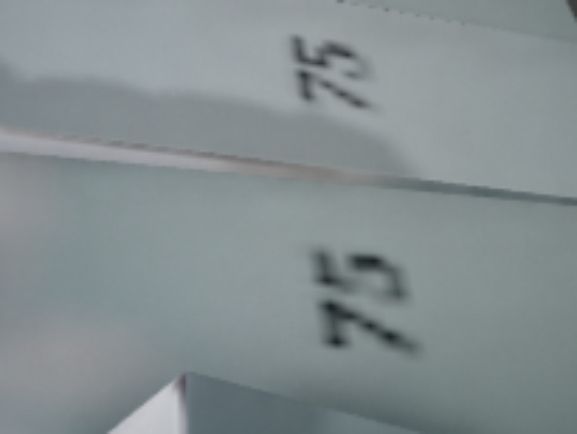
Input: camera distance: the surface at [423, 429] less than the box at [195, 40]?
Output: Yep.
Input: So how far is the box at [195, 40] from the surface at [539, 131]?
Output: About 90 mm.
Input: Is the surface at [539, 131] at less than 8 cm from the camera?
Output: Nope.
